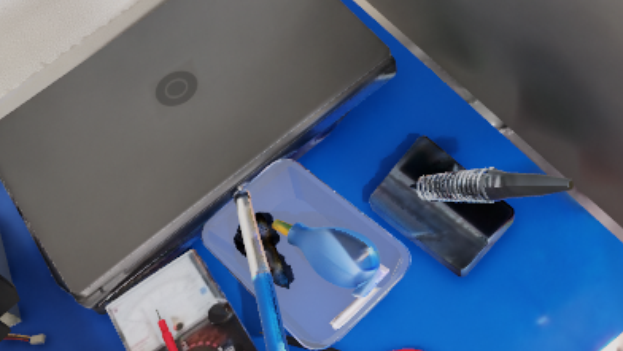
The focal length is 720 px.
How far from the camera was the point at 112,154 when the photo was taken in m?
0.722

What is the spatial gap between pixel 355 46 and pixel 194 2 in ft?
0.665

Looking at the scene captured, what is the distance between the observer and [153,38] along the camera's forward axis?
0.791 metres

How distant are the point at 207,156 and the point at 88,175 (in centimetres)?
12.6

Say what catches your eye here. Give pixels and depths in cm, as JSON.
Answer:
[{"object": "grey closed laptop", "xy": [112, 126], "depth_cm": 74.1}, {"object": "blue air blower bulb", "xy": [358, 258], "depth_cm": 61.0}]

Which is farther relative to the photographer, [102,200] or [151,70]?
[151,70]

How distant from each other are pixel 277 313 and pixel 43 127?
1.147 feet

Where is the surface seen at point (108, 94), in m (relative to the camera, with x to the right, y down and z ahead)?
(-0.215, -0.086, 0.765)

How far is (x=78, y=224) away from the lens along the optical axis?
2.255ft

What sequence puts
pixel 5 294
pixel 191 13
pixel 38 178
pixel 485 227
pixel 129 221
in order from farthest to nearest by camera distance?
pixel 191 13, pixel 38 178, pixel 129 221, pixel 485 227, pixel 5 294

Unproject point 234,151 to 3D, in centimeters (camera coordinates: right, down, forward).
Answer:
(-7.4, -2.3, 68.9)

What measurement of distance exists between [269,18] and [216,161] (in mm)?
177

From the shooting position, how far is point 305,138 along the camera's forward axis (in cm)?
69.6

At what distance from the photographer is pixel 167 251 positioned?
0.687m

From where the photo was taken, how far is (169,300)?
647mm

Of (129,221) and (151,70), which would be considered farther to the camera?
(151,70)

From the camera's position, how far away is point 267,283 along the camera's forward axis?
605 mm

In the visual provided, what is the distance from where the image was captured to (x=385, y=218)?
2.197 feet
